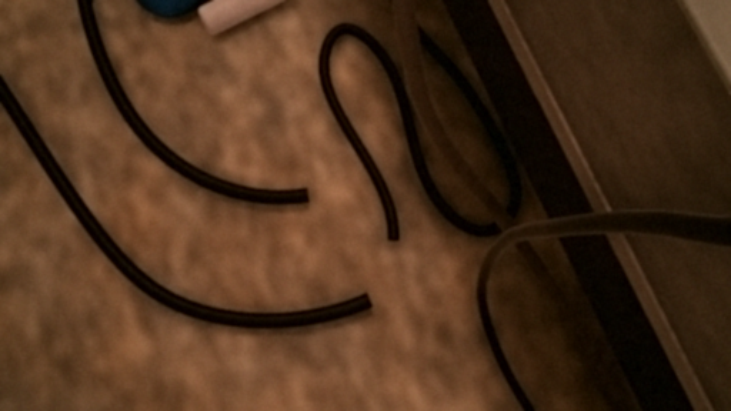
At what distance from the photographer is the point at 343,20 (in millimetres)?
661

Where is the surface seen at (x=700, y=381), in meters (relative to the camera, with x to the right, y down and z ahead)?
(0.108, 0.057, 0.274)

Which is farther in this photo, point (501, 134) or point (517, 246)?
point (501, 134)

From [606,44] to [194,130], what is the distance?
0.439 metres

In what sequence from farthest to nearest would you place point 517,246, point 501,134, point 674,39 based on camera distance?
point 501,134 → point 517,246 → point 674,39

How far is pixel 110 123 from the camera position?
639mm

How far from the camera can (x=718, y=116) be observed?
7.97 inches

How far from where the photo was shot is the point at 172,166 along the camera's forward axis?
0.619 meters

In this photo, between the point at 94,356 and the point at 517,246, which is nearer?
the point at 517,246

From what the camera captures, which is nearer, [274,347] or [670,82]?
[670,82]

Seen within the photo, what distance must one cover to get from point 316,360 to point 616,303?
0.214 m

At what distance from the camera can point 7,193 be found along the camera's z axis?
0.625 meters

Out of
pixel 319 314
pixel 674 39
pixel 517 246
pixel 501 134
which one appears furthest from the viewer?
pixel 501 134

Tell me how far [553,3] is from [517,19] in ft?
0.120

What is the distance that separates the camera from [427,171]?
61.8 cm

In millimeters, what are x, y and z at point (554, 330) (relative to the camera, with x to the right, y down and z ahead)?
(133, 88, 595)

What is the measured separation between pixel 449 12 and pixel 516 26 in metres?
0.360

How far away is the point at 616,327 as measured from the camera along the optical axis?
0.592 metres

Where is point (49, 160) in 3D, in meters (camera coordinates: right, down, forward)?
(-0.231, -0.033, 0.619)

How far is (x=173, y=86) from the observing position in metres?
0.647

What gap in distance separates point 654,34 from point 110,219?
1.582 feet

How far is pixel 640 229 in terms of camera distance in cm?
22.8

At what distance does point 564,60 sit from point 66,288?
0.442 m
